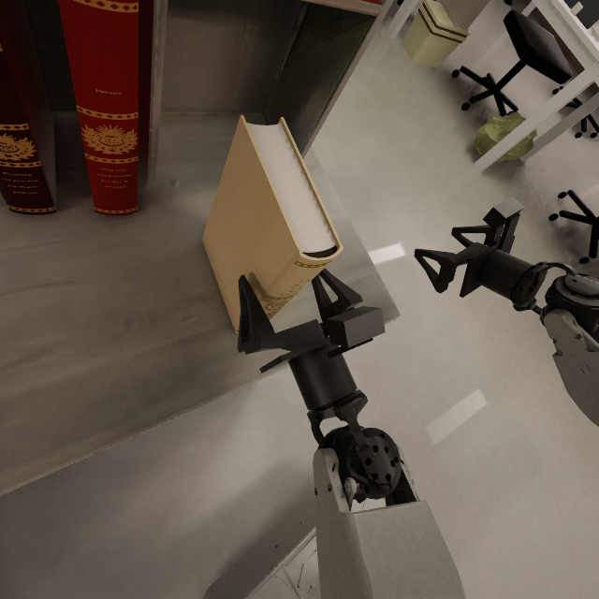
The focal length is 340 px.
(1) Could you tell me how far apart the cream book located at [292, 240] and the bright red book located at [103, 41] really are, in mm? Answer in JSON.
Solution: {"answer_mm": 212}
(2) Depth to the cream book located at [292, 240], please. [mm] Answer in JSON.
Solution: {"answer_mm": 290}
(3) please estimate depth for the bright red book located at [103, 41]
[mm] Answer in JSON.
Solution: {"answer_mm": 267}
